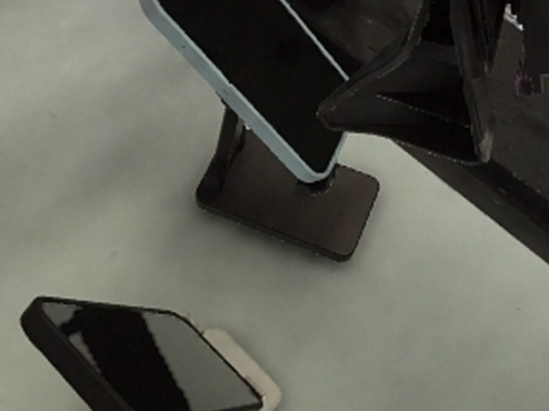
Query: Of the two, point (475, 58) and the black phone stand seen at (294, 212), which is closest to the camera?
Result: point (475, 58)
Query: I need to know which is nearer the camera, point (248, 139) or point (262, 21).
Result: point (262, 21)
Query: Which is farther from the spot the photo was taken from, point (101, 322) or point (315, 19)?
Result: point (315, 19)
